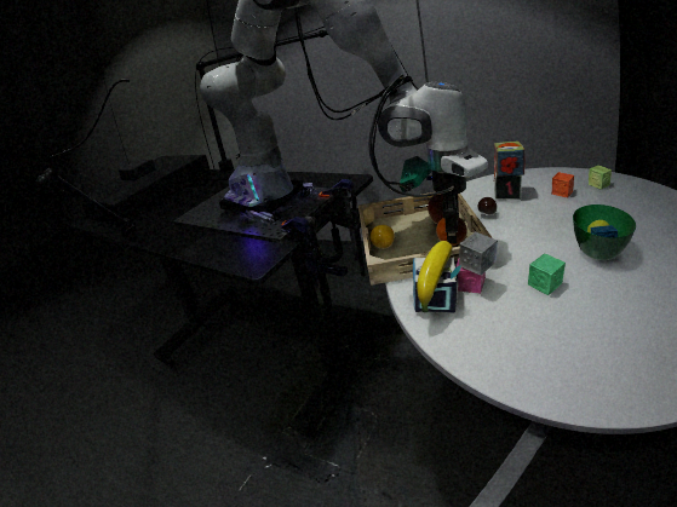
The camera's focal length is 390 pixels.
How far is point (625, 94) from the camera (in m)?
1.561
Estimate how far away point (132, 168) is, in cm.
135.0
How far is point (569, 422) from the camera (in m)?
0.457
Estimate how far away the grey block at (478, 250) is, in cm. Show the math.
Actual size ≈ 7.5 cm
Endpoints: (471, 271), (484, 235)
Size in the image = √((484 - 471)² + (271 - 235)²) = 38 px
Depth = focal length × actual size / size in the image = 390 × 7.5 / 38 = 77.0 cm
